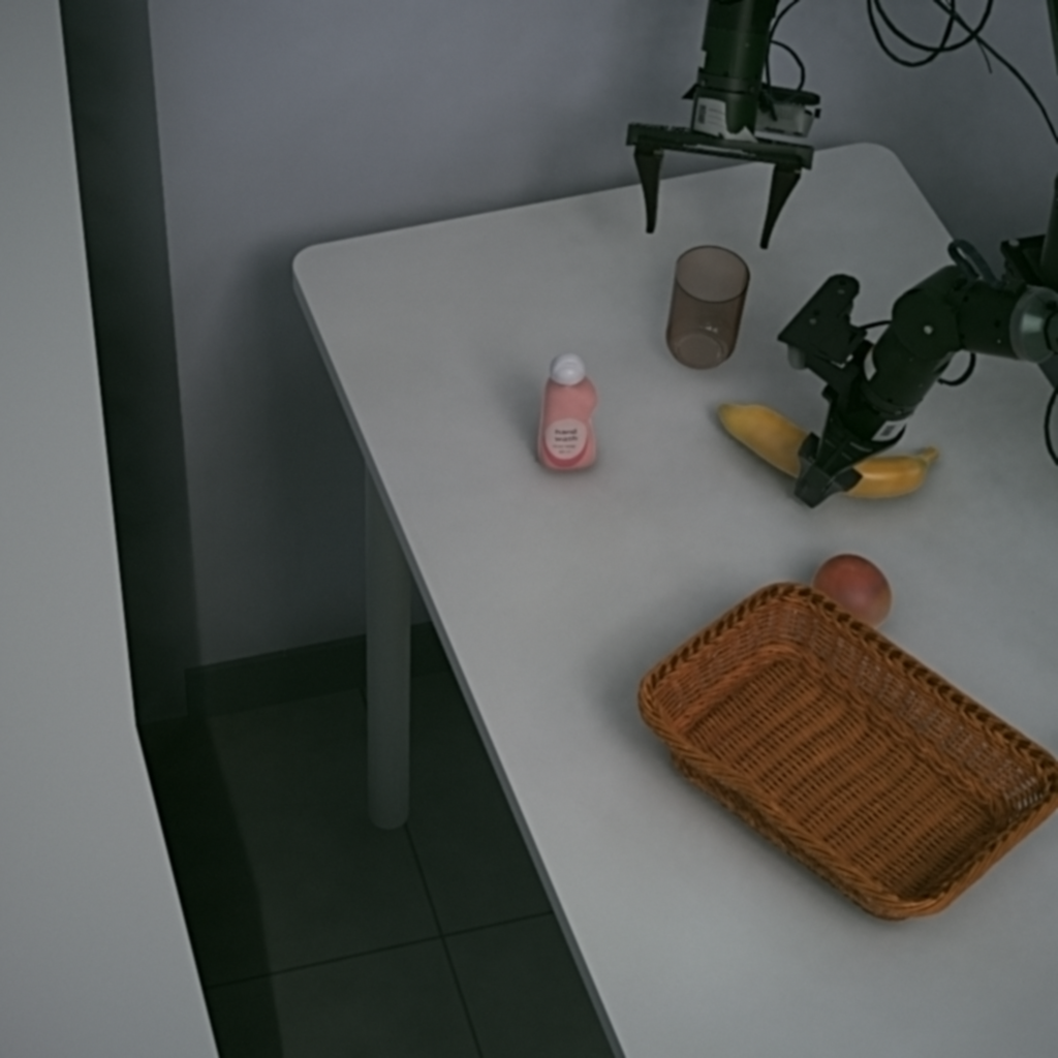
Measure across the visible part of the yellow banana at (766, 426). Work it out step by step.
Physical span ~ 3.7 cm
Edges: (752, 449), (776, 412)
Span in pixels = sqrt((776 - 752)**2 + (449 - 412)**2) = 44 px
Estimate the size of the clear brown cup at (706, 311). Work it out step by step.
Physical span ~ 11.5 cm
Edges: (698, 369), (716, 245)
Span in pixels = sqrt((716 - 698)**2 + (369 - 245)**2) = 125 px
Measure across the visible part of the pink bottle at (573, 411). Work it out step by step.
Physical span ~ 4.3 cm
Edges: (541, 410), (592, 412)
Span in pixels = sqrt((592 - 541)**2 + (412 - 410)**2) = 51 px
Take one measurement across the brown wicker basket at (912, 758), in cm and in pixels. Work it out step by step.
Physical span ~ 29.4 cm
Edges: (690, 637), (997, 861)
Span in pixels = sqrt((997 - 690)**2 + (861 - 637)**2) = 380 px
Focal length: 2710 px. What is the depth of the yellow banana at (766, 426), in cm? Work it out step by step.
Depth = focal length * physical span / span in pixels = 2710 * 3.7 / 44 = 227.9 cm
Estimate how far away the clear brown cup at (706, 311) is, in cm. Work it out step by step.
Depth = focal length * physical span / span in pixels = 2710 * 11.5 / 125 = 249.3 cm
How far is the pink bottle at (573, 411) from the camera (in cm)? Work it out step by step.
Depth = focal length * physical span / span in pixels = 2710 * 4.3 / 51 = 228.5 cm
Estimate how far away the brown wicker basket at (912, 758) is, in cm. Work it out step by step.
Depth = focal length * physical span / span in pixels = 2710 * 29.4 / 380 = 209.7 cm
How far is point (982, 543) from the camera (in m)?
2.26
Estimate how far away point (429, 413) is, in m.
2.34
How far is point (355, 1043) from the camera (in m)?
2.78
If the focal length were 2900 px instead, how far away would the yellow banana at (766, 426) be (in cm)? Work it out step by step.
Depth = focal length * physical span / span in pixels = 2900 * 3.7 / 44 = 243.9 cm
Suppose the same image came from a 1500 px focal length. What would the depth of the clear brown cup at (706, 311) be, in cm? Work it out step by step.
Depth = focal length * physical span / span in pixels = 1500 * 11.5 / 125 = 138.0 cm
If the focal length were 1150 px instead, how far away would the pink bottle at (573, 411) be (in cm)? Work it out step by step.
Depth = focal length * physical span / span in pixels = 1150 * 4.3 / 51 = 97.0 cm
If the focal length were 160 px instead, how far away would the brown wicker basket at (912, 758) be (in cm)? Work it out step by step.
Depth = focal length * physical span / span in pixels = 160 * 29.4 / 380 = 12.4 cm
